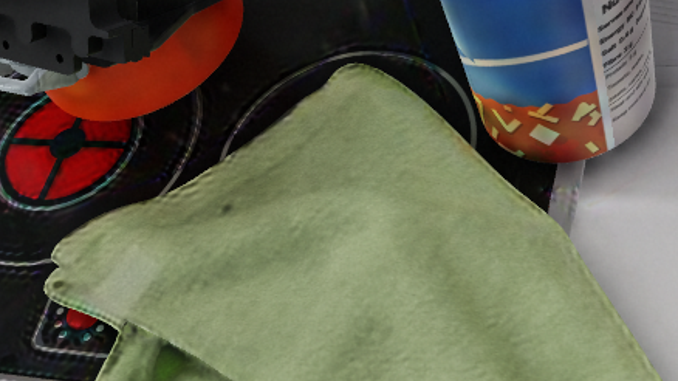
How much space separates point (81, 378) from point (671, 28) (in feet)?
0.746

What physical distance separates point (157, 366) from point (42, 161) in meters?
0.118

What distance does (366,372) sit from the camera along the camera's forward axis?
1.069 ft

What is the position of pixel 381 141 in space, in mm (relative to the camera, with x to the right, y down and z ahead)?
(14, -16, 380)

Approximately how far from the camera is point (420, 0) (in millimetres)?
428

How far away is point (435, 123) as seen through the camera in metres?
0.385

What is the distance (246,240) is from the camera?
0.366 meters

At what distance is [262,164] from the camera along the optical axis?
0.397m

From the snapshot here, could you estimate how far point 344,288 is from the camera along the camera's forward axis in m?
0.341

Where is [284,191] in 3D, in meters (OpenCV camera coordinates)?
(-0.018, 0.000, 0.379)

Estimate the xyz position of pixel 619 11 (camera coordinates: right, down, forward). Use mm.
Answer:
(78, -49, 321)

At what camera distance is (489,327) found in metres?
0.326

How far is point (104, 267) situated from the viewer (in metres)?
0.380

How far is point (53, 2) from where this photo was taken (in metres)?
0.304
